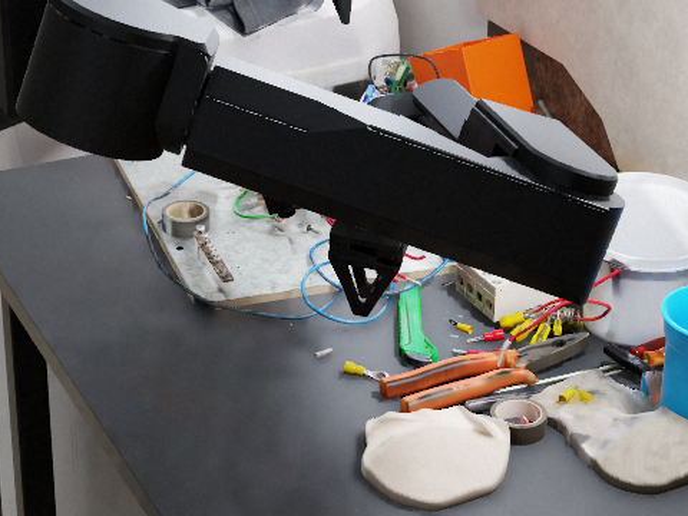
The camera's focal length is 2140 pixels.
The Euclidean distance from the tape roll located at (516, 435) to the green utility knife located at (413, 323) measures 0.22 meters.
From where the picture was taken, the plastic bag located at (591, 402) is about 1.99 meters away.
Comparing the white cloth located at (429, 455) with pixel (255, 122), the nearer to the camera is pixel (255, 122).
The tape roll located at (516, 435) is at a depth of 1.96 meters.
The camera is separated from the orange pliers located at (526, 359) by 2.06 meters.
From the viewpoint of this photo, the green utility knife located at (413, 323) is 2.13 meters away.
